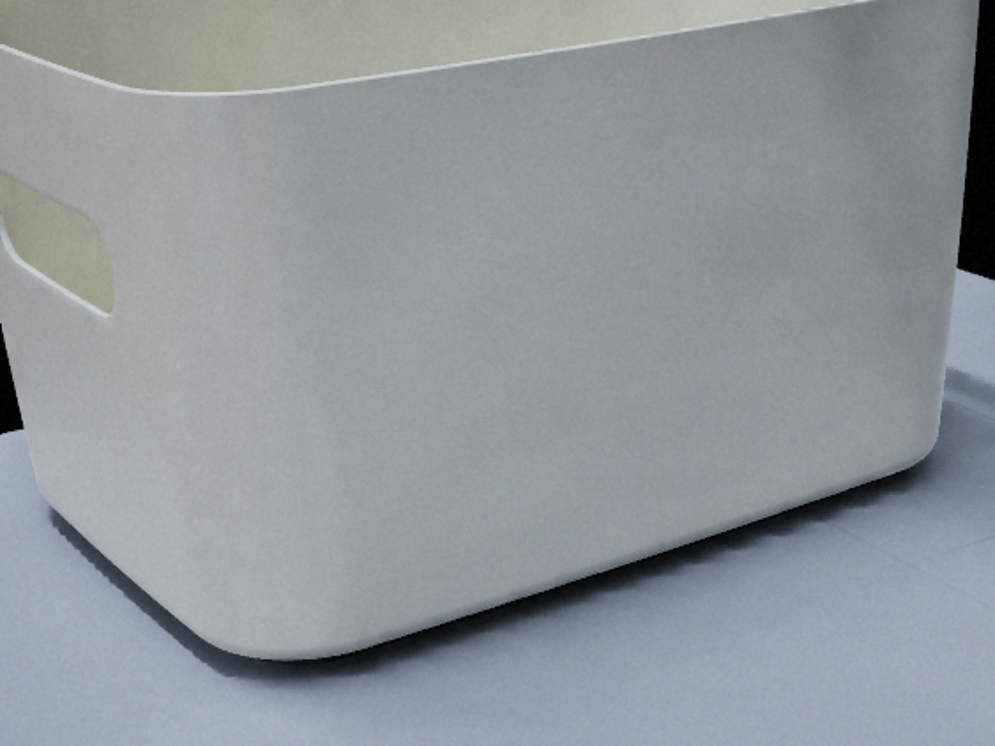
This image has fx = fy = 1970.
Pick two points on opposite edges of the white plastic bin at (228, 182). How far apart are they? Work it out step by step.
Actual size ≈ 26.2 cm
Edge pixels: (5, 346), (959, 236)
Size in pixels = sqrt((959 - 5)^2 + (346 - 236)^2) = 960 px
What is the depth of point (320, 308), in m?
0.44
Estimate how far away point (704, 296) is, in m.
0.50
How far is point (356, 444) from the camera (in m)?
0.46
